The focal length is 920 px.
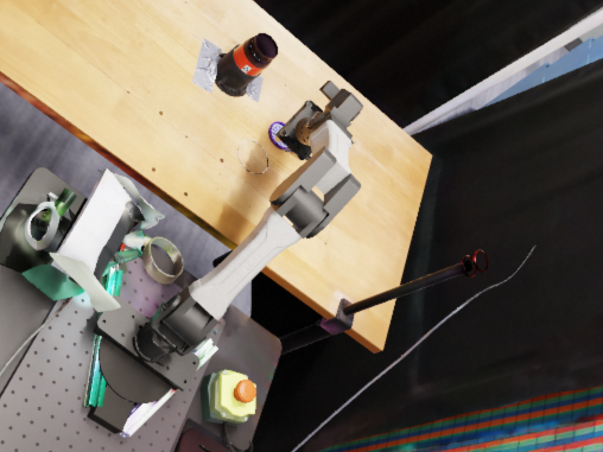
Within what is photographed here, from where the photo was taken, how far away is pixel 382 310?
2.05 meters

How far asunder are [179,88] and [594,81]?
100.3 cm

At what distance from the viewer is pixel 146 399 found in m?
1.56

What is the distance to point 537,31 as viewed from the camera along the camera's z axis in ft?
7.44

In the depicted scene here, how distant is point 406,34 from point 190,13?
68.8 centimetres

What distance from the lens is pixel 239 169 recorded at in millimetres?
1918

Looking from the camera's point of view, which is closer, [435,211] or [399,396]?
[399,396]

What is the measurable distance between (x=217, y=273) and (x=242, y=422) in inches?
13.71

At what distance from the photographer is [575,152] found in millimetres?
2045

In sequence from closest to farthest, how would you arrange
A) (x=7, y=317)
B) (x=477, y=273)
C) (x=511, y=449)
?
1. (x=7, y=317)
2. (x=511, y=449)
3. (x=477, y=273)

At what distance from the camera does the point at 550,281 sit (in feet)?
6.29

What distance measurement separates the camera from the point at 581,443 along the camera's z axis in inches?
70.52

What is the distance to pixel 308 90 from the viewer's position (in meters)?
2.14

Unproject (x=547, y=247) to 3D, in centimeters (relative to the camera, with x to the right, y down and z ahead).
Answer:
(51.8, 4.5, 195.0)

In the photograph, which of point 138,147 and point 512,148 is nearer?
point 138,147

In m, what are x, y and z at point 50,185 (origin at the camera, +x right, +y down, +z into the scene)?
(-0.449, -0.072, 1.635)

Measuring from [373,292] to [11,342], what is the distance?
845mm
